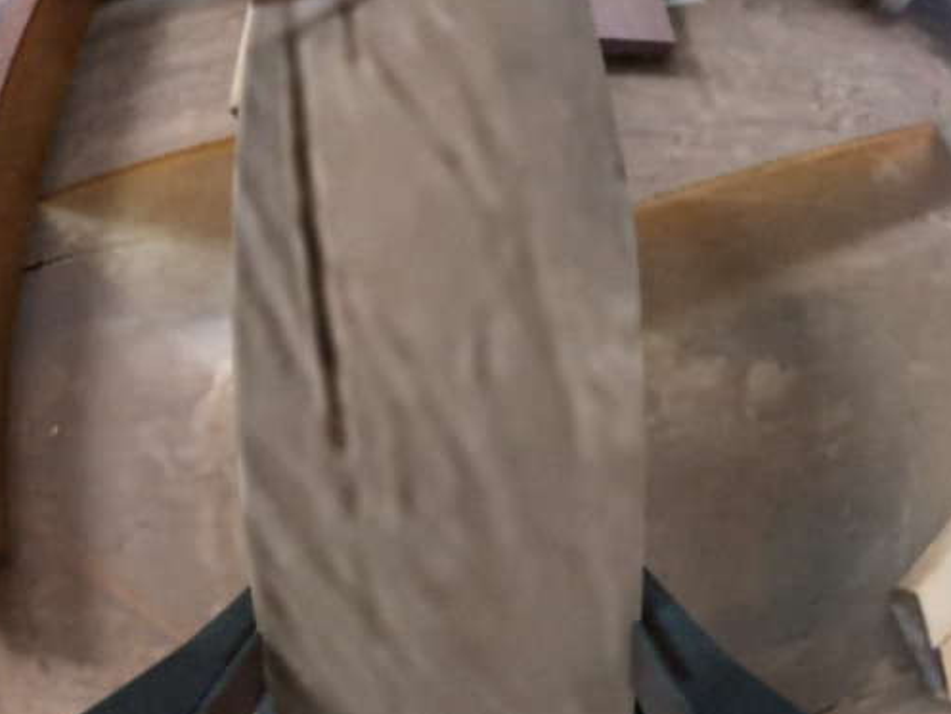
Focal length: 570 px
For the fingertips to be even with the pale offcut near (950,661), the arm must advance 1.0 cm.
Horizontally, the pale offcut near (950,661) is offset from the gripper to the right.
